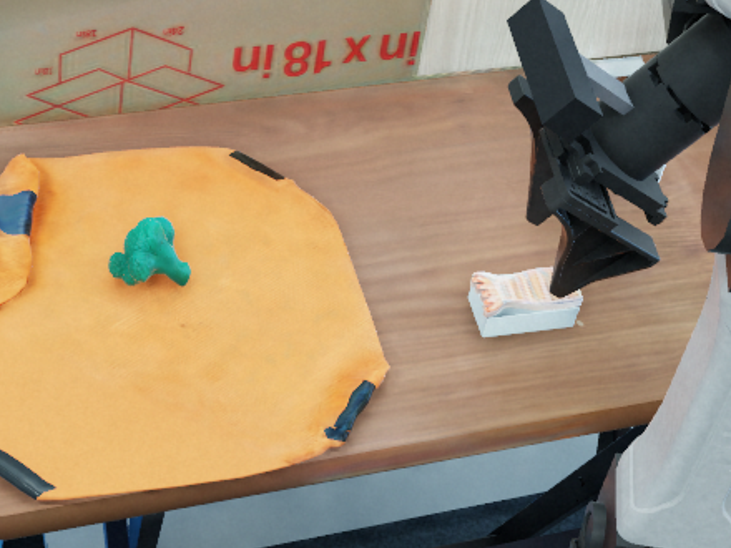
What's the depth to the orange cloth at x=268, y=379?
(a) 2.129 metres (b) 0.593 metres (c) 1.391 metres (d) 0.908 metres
d
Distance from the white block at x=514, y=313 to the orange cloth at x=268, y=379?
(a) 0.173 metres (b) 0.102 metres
a
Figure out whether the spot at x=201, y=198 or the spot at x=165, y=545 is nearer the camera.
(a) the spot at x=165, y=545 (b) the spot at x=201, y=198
b
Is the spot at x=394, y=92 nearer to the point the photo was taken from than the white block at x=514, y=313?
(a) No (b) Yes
a
